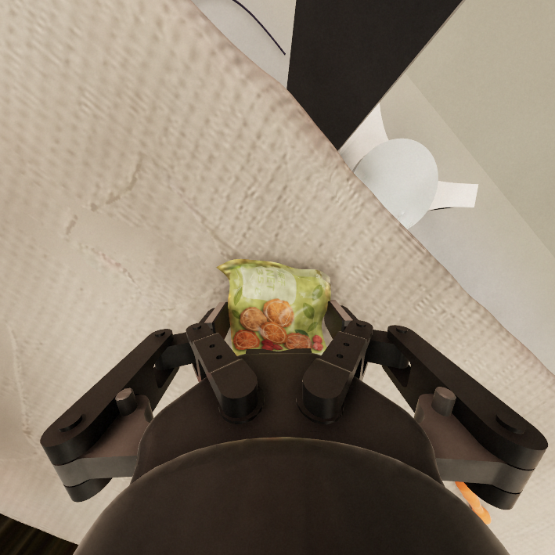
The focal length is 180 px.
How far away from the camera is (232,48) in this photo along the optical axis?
0.117 meters

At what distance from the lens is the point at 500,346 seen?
7.08 inches

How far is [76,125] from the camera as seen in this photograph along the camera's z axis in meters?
0.122

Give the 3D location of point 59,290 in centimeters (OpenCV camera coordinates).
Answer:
(-19.4, 1.2, 15.0)

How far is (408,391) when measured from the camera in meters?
0.083

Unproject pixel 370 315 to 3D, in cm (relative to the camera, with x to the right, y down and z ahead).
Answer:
(8.3, 3.5, 16.7)

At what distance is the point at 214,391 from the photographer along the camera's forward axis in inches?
2.32

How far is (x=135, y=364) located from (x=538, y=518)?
0.527 metres

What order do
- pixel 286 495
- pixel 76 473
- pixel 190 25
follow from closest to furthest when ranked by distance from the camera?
pixel 286 495
pixel 76 473
pixel 190 25

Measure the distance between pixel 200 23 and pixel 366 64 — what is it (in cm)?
19.2

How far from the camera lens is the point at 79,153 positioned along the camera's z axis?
0.414 ft

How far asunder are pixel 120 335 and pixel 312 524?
8.38 inches

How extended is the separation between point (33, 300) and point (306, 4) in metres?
0.408

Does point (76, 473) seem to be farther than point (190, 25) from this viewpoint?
No

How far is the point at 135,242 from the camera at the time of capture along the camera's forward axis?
143 mm

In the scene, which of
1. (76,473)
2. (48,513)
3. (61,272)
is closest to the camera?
(76,473)

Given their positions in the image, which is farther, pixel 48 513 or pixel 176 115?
pixel 48 513

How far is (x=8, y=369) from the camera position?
167 millimetres

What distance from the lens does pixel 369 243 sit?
0.151 metres

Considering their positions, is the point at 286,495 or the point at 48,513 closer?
the point at 286,495

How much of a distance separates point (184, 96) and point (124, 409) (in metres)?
0.178

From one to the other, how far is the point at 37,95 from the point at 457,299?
1.153 feet

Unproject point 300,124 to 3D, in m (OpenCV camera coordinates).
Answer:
(0.015, -0.105, 0.129)
